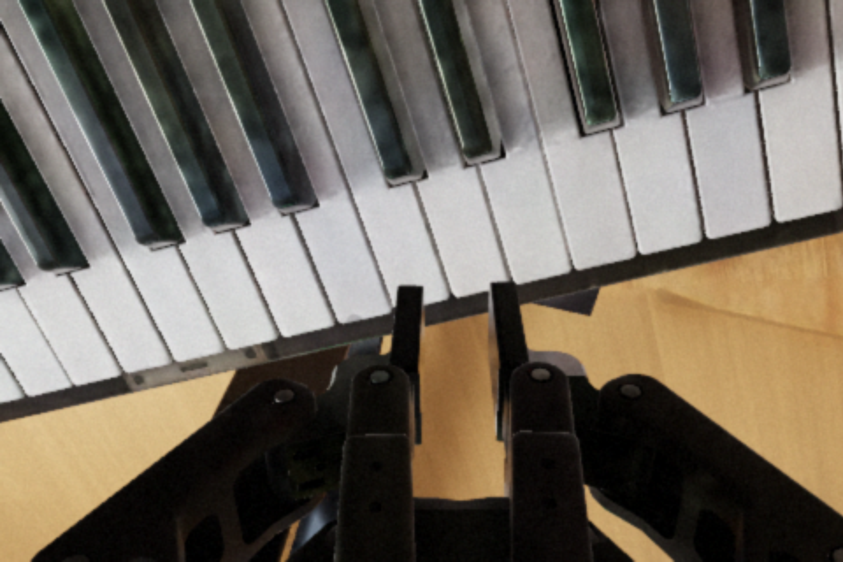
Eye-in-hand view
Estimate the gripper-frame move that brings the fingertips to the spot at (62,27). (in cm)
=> 12.8 to the left, 5.4 up and 9.0 forward
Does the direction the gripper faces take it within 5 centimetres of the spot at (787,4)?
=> No.
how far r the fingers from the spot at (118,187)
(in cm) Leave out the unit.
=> 14.4
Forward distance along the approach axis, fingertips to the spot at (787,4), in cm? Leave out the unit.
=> 8.1
